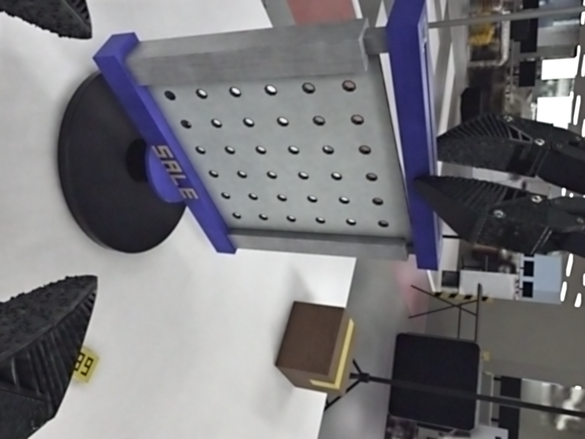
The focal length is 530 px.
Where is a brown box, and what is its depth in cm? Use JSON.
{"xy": [316, 345], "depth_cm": 70.0}
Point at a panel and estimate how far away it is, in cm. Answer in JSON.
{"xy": [334, 104], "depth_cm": 31.7}
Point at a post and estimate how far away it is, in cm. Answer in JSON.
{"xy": [333, 248], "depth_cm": 42.2}
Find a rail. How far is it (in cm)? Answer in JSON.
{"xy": [412, 27], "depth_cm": 25.2}
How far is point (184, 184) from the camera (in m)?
0.410
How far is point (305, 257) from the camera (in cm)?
78.7
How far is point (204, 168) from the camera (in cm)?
40.5
